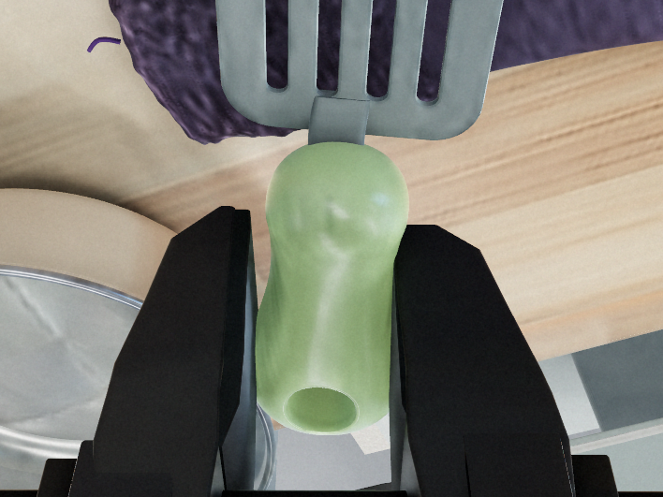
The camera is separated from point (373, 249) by 12 cm.
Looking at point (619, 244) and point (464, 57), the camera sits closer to point (464, 57).
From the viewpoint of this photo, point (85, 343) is 21 cm away.
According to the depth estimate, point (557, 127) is 17 cm from the camera.
